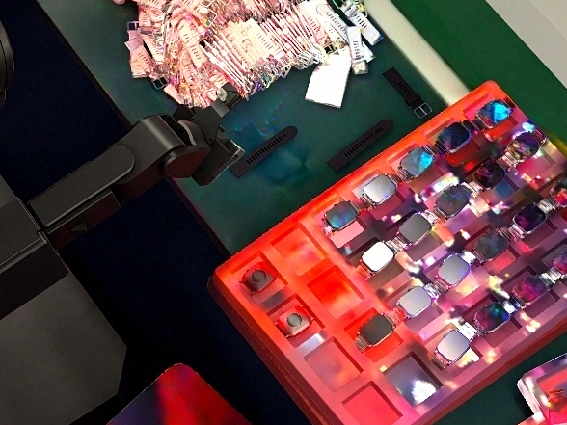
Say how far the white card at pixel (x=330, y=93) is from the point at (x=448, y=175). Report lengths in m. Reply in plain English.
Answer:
0.24 meters or so.
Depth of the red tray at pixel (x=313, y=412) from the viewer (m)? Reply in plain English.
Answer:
2.44 meters.
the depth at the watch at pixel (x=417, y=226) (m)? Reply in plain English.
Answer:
Estimated at 2.52 meters.
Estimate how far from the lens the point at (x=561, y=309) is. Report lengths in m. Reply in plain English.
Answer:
2.48 meters or so.
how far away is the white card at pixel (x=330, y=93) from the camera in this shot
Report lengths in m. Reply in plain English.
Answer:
Approximately 2.70 meters.
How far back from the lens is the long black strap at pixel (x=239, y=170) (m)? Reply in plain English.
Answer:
It's about 2.63 meters away.
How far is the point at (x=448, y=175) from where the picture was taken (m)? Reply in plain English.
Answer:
That's 2.58 meters.
